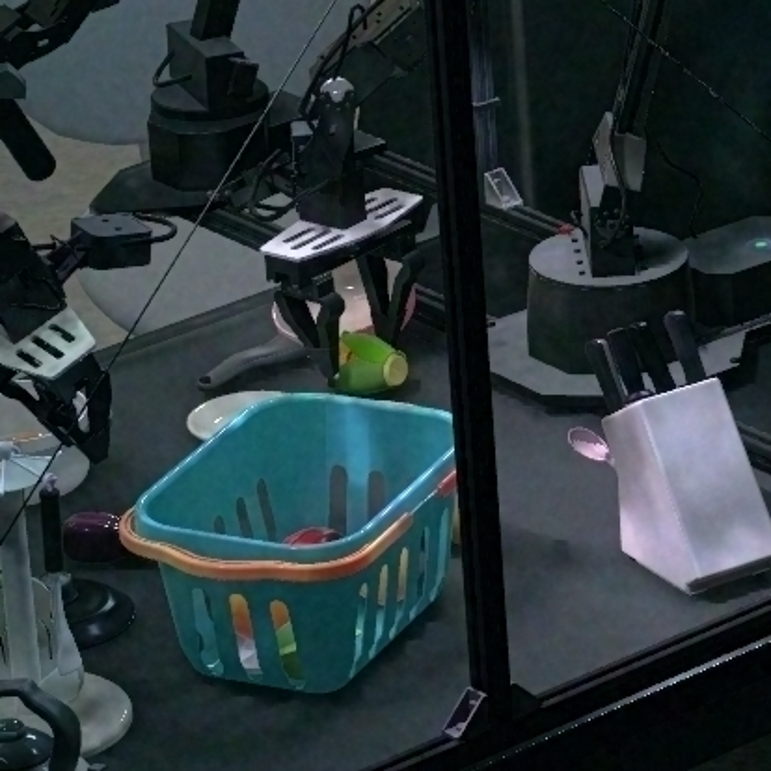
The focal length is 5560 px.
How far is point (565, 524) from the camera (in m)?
4.08
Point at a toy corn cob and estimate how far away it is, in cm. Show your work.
Position in the image: (375, 356)
Opposite edges: (361, 394), (378, 338)
Span in pixels = √((378 - 361)² + (394 - 338)²) = 59 px
True span ≈ 4.5 cm
Distance from the camera = focal length × true span / span in pixels = 5560 × 4.5 / 59 = 424.1 cm
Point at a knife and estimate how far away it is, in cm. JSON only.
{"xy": [686, 338], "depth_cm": 398.2}
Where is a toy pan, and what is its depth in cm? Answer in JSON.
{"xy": [280, 351], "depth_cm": 435.3}
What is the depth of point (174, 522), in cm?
387.1
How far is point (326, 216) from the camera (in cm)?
425.7
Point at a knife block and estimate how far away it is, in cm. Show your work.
Position in the image: (680, 503)
Opposite edges: (647, 398), (715, 586)
Span in pixels = √((715 - 647)² + (586 - 398)²) = 200 px
True span ≈ 14.3 cm
Distance from the camera = focal length × true span / span in pixels = 5560 × 14.3 / 200 = 397.5 cm
